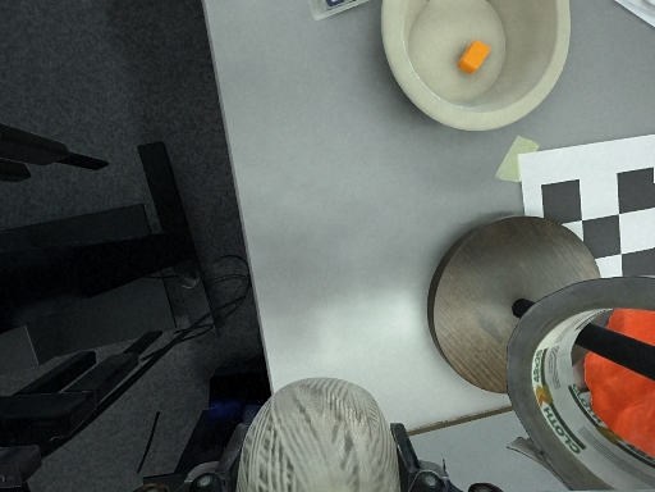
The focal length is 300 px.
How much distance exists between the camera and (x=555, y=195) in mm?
289

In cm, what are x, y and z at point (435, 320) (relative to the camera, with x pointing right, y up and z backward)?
(9.8, -6.8, -27.3)

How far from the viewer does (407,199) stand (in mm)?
276

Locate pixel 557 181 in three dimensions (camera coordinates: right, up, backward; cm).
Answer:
(21.9, 6.2, -28.8)

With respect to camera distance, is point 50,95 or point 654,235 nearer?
point 654,235

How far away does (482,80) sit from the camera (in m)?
0.27

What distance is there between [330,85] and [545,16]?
18.0 centimetres

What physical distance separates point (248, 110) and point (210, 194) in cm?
77.7

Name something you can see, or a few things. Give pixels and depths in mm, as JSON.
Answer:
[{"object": "small orange block", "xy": [470, 67], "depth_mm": 258}]

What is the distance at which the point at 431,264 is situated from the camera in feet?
0.93

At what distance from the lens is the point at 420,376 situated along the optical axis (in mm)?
294

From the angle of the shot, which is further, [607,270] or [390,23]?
[607,270]

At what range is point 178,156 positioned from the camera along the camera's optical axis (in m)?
0.94

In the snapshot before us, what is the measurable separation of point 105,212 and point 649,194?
109.4 centimetres

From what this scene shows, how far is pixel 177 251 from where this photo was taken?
2.692ft

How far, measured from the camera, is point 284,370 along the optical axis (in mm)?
279

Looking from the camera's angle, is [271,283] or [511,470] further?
[511,470]

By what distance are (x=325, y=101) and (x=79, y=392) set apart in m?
0.34
